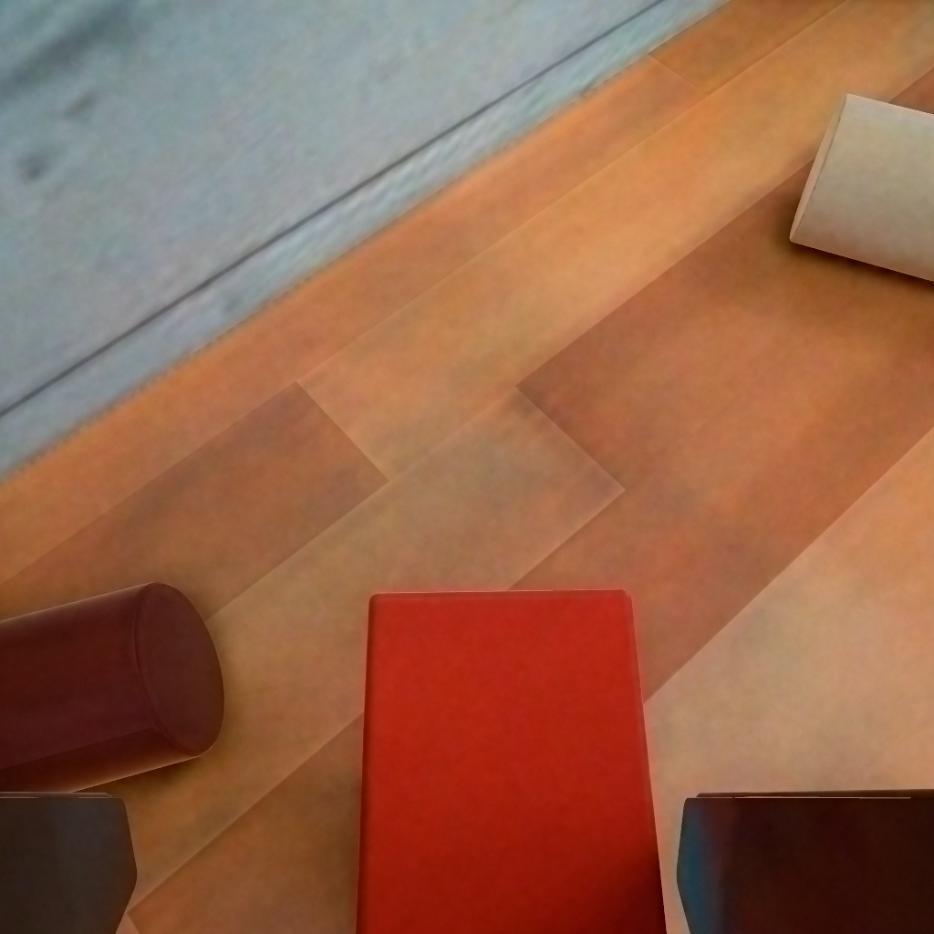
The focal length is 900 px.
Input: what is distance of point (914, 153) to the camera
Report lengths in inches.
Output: 6.5 inches
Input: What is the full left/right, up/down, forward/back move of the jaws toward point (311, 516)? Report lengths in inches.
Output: 0.9 inches left; 0.1 inches up; 2.9 inches forward
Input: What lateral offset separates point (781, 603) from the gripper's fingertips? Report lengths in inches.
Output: 2.4 inches right
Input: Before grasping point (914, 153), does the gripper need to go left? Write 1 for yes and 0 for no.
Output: 0
